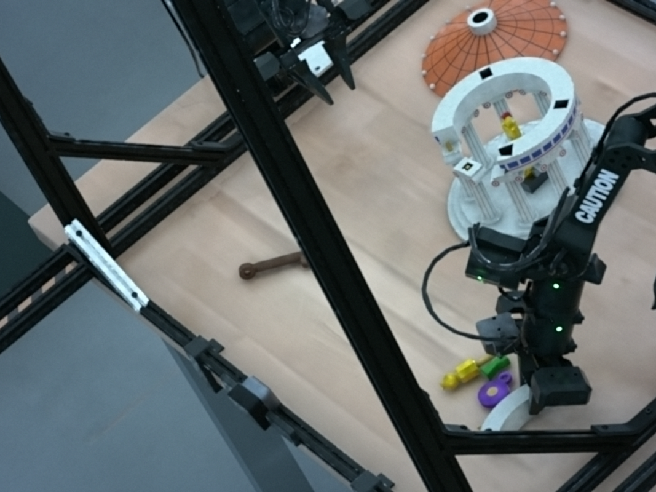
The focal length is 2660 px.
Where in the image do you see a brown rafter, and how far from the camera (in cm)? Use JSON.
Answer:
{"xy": [294, 256], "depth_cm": 341.8}

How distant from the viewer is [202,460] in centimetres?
447.6

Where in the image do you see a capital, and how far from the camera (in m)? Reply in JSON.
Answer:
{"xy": [479, 171], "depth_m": 3.254}

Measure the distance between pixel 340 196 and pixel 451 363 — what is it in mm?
381

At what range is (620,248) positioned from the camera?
322.4 centimetres

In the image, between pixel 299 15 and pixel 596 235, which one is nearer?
pixel 596 235

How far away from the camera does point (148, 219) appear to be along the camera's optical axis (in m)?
3.577

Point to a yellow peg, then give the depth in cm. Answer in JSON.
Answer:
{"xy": [461, 373], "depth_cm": 315.1}

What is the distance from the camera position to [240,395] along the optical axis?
3.219 m

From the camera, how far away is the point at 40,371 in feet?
15.747

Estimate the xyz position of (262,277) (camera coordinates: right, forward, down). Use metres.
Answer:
(-0.085, 3.435, 0.041)

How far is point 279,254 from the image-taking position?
3.454 meters

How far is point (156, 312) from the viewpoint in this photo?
344.3 centimetres

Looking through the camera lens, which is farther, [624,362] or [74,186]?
[74,186]

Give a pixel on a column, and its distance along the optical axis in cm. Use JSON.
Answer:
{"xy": [492, 214], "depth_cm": 330.6}

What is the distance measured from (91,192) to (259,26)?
35.4cm

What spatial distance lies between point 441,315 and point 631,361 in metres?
0.279

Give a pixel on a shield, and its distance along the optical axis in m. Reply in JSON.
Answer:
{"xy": [489, 393], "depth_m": 3.122}

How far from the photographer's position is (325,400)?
3.234 metres

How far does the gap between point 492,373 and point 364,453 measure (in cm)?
17.9

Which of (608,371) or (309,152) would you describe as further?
(309,152)

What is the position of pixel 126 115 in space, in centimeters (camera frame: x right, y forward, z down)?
(-39.7, 524.5, -25.6)
